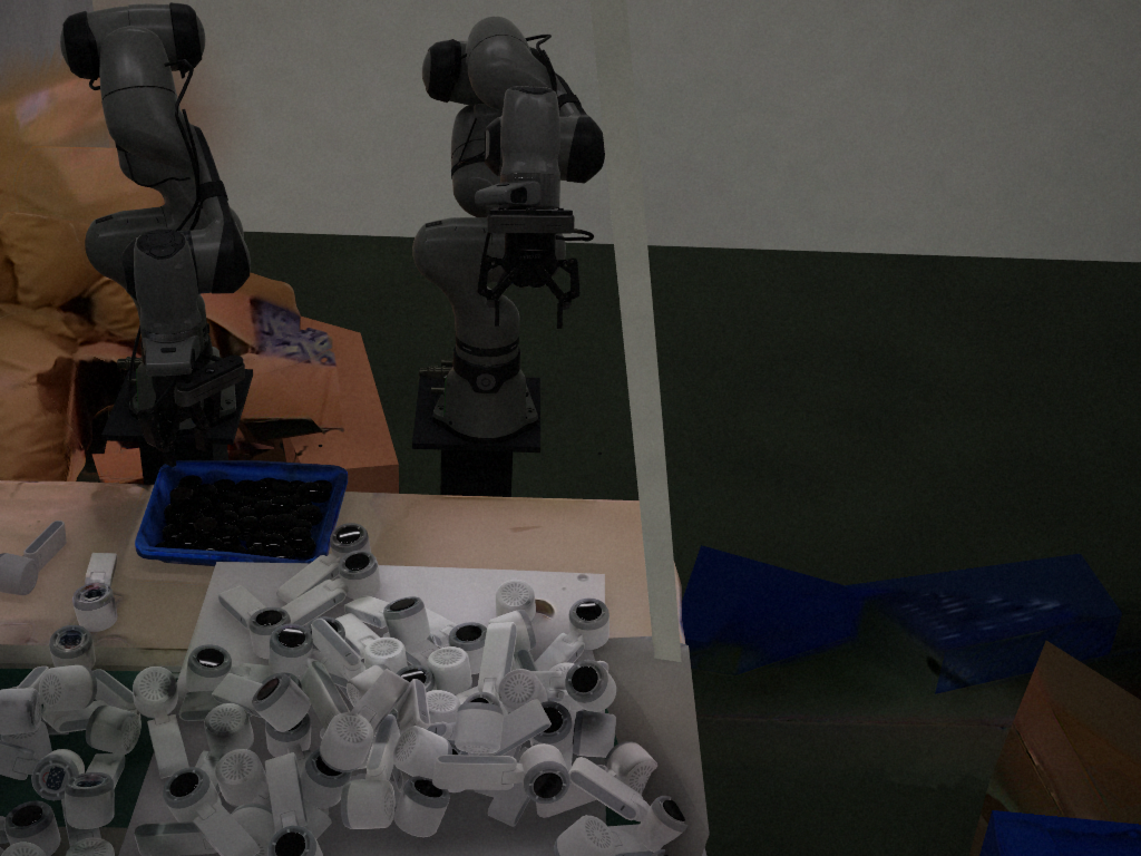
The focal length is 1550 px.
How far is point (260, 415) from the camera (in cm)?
357.2
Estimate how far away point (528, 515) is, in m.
2.576
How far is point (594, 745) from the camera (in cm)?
202.5
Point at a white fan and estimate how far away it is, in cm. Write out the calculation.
Pixel: (67, 711)
Edge pixels: (42, 702), (95, 695)
Apparent size = sqrt((95 - 42)^2 + (702 - 695)^2) = 53 px
Actual size: about 6.8 cm
Distance from the camera = focal length * actual size / apparent size = 1550 * 6.8 / 53 = 198.9 cm
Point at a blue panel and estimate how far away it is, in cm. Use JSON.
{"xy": [777, 614], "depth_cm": 342.8}
